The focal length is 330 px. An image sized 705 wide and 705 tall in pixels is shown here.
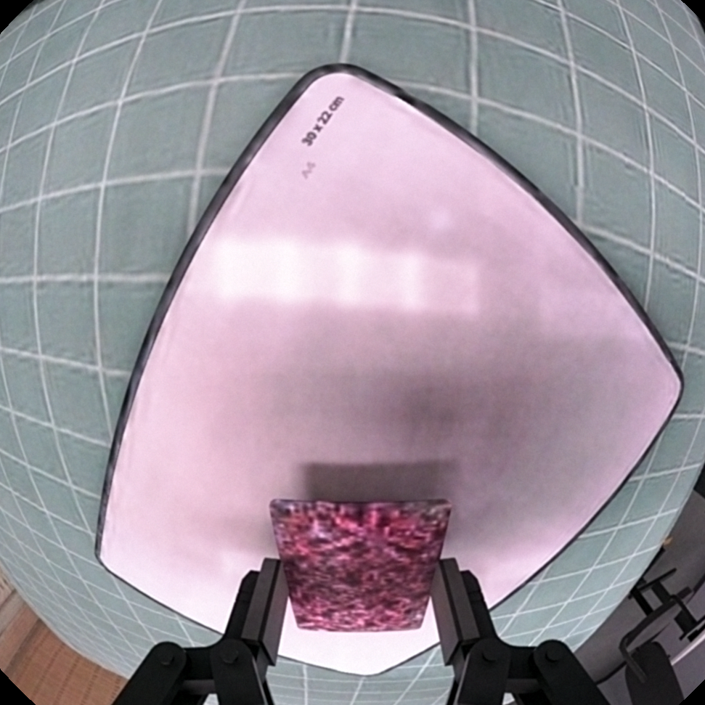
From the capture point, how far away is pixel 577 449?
0.381ft

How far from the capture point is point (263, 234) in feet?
0.316

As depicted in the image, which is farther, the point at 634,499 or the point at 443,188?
the point at 634,499

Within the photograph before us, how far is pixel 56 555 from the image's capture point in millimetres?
153

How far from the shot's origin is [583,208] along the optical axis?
0.096 m

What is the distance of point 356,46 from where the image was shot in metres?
0.082

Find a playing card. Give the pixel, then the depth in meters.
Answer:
(337, 554), 0.098 meters

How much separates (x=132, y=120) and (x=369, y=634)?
28.8 cm

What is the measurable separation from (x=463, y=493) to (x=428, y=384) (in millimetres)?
52

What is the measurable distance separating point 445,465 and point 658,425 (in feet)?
0.401

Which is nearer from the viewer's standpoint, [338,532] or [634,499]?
[338,532]

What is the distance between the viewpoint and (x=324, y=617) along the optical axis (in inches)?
4.32

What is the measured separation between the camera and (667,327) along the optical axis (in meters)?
0.107

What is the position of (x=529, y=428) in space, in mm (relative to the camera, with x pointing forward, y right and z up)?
(113, 69, -29)

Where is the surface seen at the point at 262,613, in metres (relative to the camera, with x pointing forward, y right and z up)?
(0.076, -0.028, -0.079)

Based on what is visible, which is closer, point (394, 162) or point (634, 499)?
point (394, 162)

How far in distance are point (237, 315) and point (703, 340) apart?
0.764 ft

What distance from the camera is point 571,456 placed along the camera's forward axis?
0.384ft
